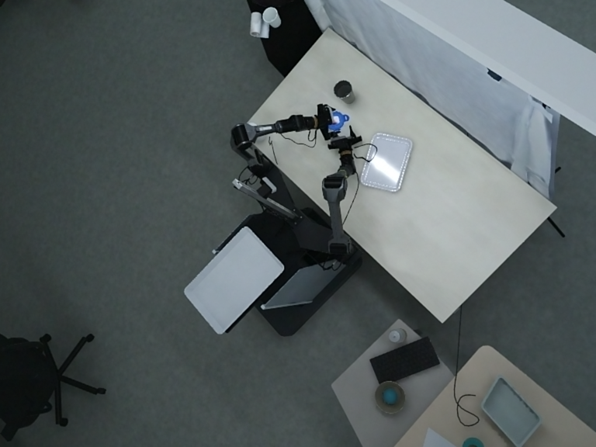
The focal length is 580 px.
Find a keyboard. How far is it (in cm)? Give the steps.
Location: (423, 355)
Opposite edges: (375, 373), (434, 349)
Size in the image = √((434 - 375)² + (373 - 349)²) = 64 px
True size ≈ 29.1 cm
Depth = focal length · true size / size in the image = 580 · 29.1 / 64 = 263.7 cm
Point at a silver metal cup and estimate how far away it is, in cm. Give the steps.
Location: (348, 94)
Opposite edges: (339, 80), (347, 103)
Size in the image = √((347 - 339)² + (103 - 80)²) = 24 px
True size ≈ 11.8 cm
Depth = focal length · true size / size in the image = 580 · 11.8 / 24 = 285.2 cm
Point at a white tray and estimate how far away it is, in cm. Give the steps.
Location: (385, 167)
Opposite edges: (378, 188), (394, 135)
Size in the image = √((394 - 378)² + (188 - 135)²) = 55 px
True size ≈ 25.6 cm
Depth = focal length · true size / size in the image = 580 · 25.6 / 55 = 270.0 cm
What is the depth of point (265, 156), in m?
2.864
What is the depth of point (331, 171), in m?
2.782
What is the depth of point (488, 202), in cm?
252.2
